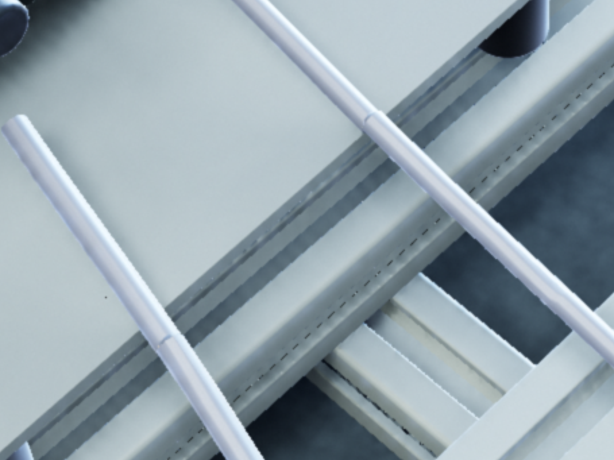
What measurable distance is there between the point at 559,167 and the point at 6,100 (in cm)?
10.6

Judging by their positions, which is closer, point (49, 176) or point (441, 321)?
point (49, 176)

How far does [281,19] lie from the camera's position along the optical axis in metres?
0.371

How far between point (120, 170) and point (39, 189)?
12 mm

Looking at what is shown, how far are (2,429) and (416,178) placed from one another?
69 mm

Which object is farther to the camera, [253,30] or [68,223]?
[253,30]

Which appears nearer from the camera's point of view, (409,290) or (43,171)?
(43,171)

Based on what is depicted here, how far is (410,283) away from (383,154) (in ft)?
0.070

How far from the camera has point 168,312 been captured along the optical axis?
355 mm

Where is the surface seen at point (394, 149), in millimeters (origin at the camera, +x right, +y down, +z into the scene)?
(13, -12, 361)

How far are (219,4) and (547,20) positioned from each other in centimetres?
5.3

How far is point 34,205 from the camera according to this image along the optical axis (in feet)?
1.197

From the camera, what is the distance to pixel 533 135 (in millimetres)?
407

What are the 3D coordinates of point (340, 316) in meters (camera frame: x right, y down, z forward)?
(0.005, 0.013, 0.389)

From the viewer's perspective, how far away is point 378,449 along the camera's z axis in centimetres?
40.6

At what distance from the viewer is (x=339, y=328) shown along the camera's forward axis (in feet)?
1.277

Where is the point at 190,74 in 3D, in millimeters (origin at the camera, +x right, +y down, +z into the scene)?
(-17, -23, 375)

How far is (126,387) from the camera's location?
37.6cm

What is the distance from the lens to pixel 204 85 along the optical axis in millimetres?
374

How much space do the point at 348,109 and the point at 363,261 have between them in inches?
1.10

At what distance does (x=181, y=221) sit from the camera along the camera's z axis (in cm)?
36.1
